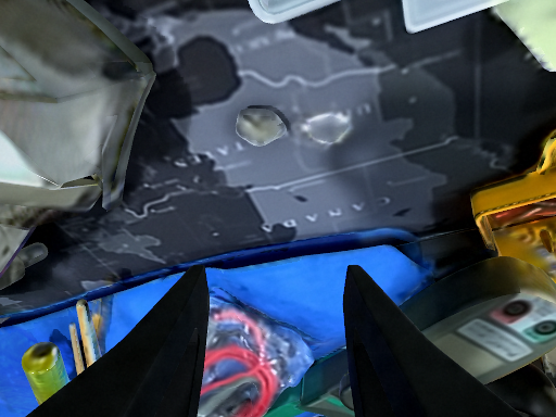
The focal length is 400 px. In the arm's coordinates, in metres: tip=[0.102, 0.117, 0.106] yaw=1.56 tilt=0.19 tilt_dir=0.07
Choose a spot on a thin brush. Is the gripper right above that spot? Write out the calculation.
Thin brush: at (77, 358)
Spot straight below the gripper: (274, 128)
Gap right in the image ≈ -0.114 m
Gap up in the image ≈ -0.141 m
Image right, in the arm's axes = (cos(yaw), sin(yaw)) = (cos(1.56), sin(1.56)) = (0.011, 1.000)
Image up, in the arm's axes = (-sin(yaw), cos(yaw)) = (-1.000, 0.011)
Move = gap right × image right + gap up × image up = -0.114 × (0.011, 1.000) + (-0.141) × (-1.000, 0.011) = (0.140, -0.116) m
Goal = tip + move = (0.102, 0.117) + (0.140, -0.116) = (0.242, 0.001) m
Length of the move = √(0.140² + (-0.116)²) = 0.182 m
Lined up (within 0.02 m)? 0.182 ≥ 0.02, so no
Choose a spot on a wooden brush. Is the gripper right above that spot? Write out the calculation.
Wooden brush: at (87, 341)
Spot straight below the gripper: (274, 128)
Gap right in the image ≈ -0.101 m
Gap up in the image ≈ -0.117 m
Image right, in the arm's axes = (cos(yaw), sin(yaw)) = (cos(1.56), sin(1.56)) = (0.011, 1.000)
Image up, in the arm's axes = (-sin(yaw), cos(yaw)) = (-1.000, 0.011)
Move = gap right × image right + gap up × image up = -0.101 × (0.011, 1.000) + (-0.117) × (-1.000, 0.011) = (0.116, -0.102) m
Goal = tip + move = (0.102, 0.117) + (0.116, -0.102) = (0.218, 0.015) m
Length of the move = √(0.116² + (-0.102)²) = 0.154 m
Lined up (within 0.02 m)? 0.154 ≥ 0.02, so no
